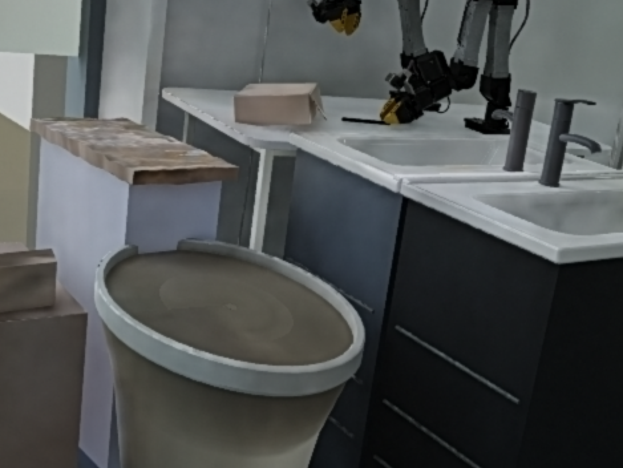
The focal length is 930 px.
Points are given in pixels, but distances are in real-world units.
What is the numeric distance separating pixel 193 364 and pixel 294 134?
0.727 m

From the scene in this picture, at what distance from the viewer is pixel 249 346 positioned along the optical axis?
5.261 ft

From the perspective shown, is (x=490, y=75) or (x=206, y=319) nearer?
(x=206, y=319)

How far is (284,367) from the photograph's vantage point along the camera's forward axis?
1.488 m

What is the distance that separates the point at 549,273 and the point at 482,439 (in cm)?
34.8

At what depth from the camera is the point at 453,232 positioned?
1.672 m

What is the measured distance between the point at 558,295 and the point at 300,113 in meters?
0.941

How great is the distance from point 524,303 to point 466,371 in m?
0.190

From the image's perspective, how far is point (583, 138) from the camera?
71.99 inches

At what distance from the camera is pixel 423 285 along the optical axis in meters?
1.750

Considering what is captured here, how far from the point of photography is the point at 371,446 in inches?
75.31

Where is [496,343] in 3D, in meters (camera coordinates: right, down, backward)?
(0.321, 0.191, -1.596)

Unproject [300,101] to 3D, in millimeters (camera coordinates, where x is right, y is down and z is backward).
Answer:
(-24, -315, -2226)

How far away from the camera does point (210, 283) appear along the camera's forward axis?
186.8cm

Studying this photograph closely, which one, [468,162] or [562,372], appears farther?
[468,162]

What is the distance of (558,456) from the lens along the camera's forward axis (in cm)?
163.5

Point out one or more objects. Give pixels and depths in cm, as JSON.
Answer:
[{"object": "white sink", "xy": [498, 153], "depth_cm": 236.4}, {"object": "brown cardboard box", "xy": [262, 96], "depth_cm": 223.0}, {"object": "tall box", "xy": [133, 162], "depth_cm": 193.8}, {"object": "large round container", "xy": [214, 460], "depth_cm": 159.6}]

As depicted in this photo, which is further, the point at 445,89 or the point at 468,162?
the point at 445,89
